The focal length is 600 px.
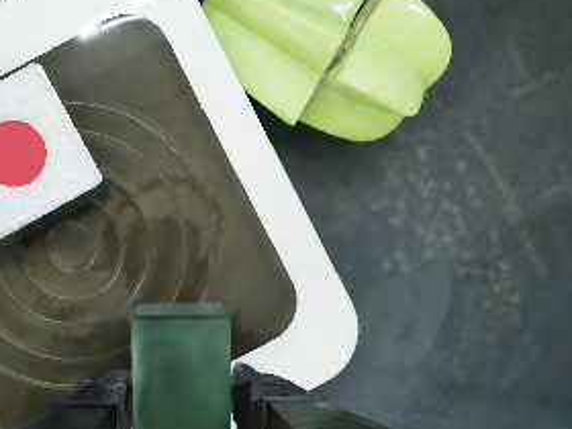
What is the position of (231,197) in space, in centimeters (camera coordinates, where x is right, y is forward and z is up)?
(-1.9, 19.0, 0.5)

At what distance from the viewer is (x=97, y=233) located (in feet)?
0.59

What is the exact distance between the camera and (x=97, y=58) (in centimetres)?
18.4

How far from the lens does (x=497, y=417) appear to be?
0.24 m

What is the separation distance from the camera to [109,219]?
18.1 cm

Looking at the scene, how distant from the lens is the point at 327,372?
0.19 m

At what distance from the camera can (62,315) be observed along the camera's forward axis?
17.5 centimetres

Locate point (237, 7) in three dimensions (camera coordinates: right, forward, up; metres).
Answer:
(-0.017, 0.194, 0.062)

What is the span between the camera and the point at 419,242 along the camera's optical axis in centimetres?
23.9

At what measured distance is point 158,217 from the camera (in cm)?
18.5

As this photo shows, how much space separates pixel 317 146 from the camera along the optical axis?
23.3 centimetres

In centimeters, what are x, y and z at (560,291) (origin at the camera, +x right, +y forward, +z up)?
(9.9, 25.0, -3.1)
